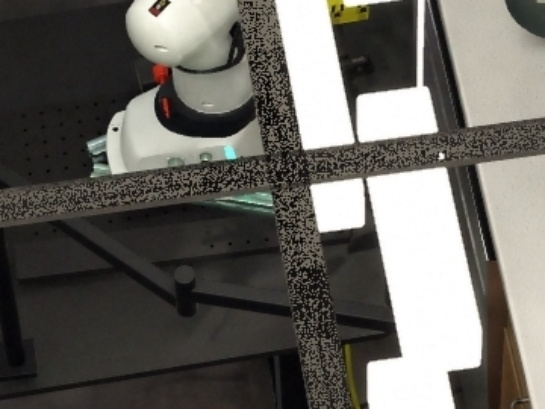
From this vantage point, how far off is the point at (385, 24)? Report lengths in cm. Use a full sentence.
The point at (385, 24) appears at a camera distance of 541 centimeters.
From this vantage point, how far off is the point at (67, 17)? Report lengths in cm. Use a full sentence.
The point at (67, 17) appears at a camera distance of 442 centimeters.
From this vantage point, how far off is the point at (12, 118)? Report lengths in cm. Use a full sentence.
The point at (12, 118) appears at a camera distance of 430 centimeters.
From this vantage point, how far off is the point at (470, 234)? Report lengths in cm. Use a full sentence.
The point at (470, 234) appears at a camera distance of 430 centimeters.
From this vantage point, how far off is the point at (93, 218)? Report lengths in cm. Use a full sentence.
The point at (93, 218) appears at a camera distance of 420 centimeters.
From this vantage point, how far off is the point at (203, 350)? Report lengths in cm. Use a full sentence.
The point at (203, 350) appears at a camera distance of 408 centimeters.
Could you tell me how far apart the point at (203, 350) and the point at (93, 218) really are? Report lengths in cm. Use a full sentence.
The distance from the point at (203, 350) to the point at (93, 218) is 26 centimeters.
